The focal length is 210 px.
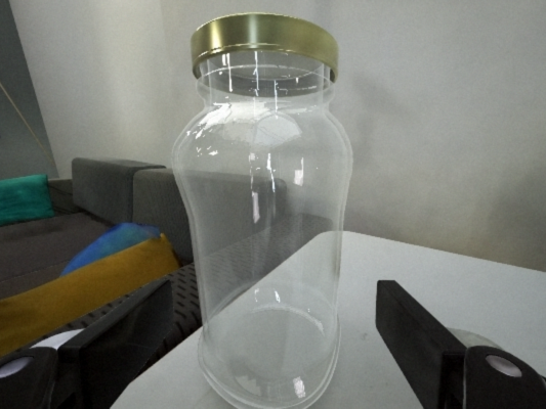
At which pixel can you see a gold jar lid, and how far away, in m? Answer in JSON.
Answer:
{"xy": [227, 29], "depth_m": 0.069}

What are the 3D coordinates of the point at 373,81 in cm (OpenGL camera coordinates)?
(22.7, 27.1, -44.0)

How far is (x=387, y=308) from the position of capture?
0.239 ft

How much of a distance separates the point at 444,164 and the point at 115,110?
62.22 inches

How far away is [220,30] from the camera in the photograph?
0.232ft

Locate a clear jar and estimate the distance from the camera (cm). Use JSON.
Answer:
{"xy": [268, 287], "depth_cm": 8.3}

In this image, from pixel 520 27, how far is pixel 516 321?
1.485ft

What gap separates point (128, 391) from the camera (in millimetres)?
126

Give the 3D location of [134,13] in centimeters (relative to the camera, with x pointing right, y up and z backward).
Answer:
(-57.4, 81.4, -94.8)

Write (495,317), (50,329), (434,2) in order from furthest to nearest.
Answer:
1. (434,2)
2. (50,329)
3. (495,317)

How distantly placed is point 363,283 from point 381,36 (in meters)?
0.499

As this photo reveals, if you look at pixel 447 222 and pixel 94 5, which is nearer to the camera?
pixel 447 222

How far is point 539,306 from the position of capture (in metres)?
0.160

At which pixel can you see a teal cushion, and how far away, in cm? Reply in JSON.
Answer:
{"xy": [4, 195], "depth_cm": 97.0}

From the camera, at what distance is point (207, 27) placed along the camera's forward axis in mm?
73

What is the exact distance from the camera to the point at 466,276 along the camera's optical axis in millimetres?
204

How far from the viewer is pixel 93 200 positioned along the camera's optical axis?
111.8cm

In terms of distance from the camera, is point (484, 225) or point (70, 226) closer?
point (484, 225)

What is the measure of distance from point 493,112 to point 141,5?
1.259 metres

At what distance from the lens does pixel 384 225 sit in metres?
0.488
